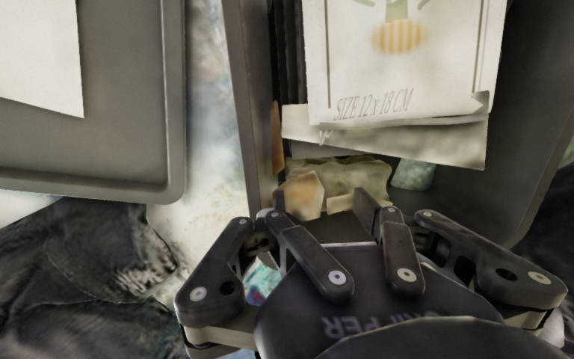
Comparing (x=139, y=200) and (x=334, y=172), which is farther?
(x=139, y=200)

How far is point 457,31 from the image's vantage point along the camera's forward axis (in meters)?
0.145

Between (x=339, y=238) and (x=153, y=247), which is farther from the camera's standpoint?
(x=153, y=247)

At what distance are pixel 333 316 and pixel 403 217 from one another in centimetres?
8.6

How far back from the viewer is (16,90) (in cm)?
19.4

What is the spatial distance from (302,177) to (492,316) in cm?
14.2

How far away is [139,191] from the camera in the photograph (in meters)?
0.237

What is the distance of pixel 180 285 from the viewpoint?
1.022ft

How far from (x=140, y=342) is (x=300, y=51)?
40.5cm

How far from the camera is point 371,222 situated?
13.6cm

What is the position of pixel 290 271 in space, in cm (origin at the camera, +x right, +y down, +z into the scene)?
(0.1, 3.8, 8.5)

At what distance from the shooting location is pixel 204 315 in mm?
67

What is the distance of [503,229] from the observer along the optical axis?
0.631 feet

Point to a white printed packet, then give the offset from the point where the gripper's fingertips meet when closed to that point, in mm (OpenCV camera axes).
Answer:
[429,70], offset (79, -97, -21)

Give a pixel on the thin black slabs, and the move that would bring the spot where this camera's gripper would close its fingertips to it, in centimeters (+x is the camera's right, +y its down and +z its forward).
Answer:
(288,13), offset (-2.5, -15.1, -0.7)

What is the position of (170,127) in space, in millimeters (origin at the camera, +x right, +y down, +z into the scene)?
(-123, -55, 215)

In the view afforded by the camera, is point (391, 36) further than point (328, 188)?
No

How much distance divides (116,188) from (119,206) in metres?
0.030

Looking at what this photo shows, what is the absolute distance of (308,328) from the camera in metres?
0.063
